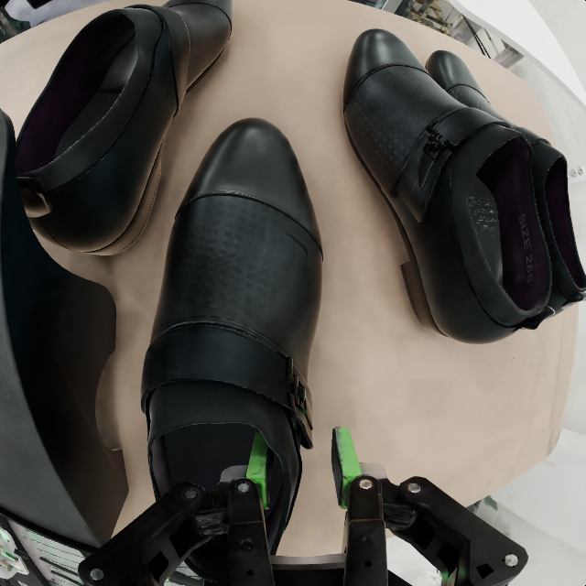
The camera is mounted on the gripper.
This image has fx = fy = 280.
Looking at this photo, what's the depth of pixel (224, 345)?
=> Around 9.8 centimeters.
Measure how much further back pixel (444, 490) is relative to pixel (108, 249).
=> Around 7.3 centimeters.
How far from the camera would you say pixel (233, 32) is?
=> Around 18.0 centimeters.
